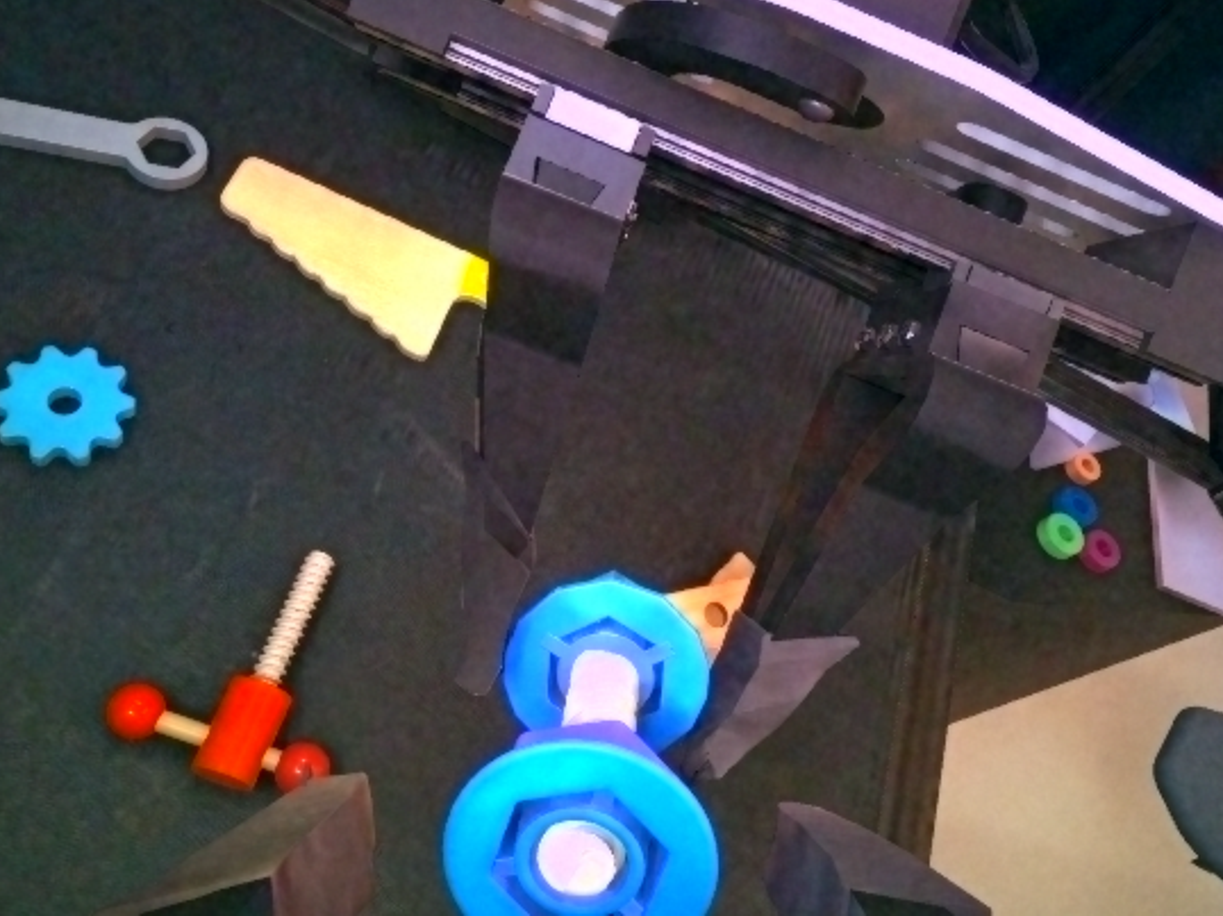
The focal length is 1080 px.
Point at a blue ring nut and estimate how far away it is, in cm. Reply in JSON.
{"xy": [583, 762], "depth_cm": 13.1}
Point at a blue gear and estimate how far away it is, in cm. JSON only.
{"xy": [51, 439], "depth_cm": 44.2}
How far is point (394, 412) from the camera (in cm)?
51.5
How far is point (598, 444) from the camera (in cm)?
54.7
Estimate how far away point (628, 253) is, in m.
0.617
